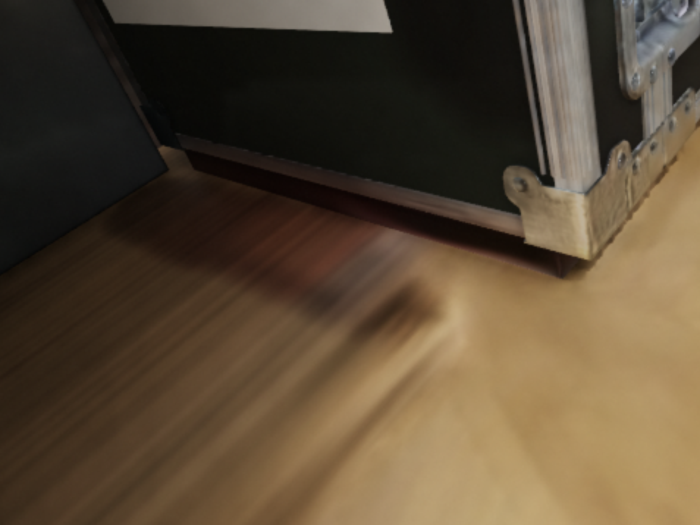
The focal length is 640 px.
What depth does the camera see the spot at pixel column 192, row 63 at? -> 46.9 cm
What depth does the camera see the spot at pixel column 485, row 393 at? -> 29.7 cm
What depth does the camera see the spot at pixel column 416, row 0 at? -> 28.4 cm
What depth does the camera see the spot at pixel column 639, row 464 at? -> 24.4 cm
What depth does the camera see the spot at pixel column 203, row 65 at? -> 46.0 cm
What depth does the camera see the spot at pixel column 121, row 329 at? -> 43.7 cm
